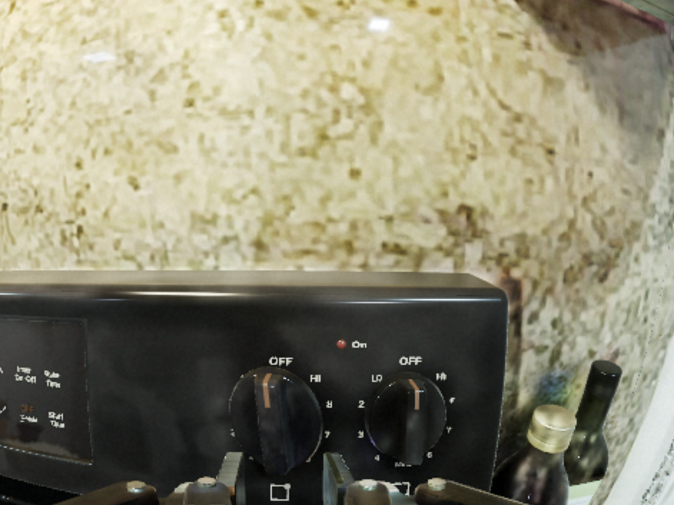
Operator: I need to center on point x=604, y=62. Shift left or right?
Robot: Right
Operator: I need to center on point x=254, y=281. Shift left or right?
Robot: Left
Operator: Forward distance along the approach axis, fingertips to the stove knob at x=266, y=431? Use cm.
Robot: 5.1 cm
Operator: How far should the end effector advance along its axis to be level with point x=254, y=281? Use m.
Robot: 0.092 m
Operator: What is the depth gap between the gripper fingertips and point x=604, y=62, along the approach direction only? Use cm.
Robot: 6.0 cm
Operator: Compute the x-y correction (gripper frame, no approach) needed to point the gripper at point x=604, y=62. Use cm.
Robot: Right by 27.1 cm, up by 26.7 cm
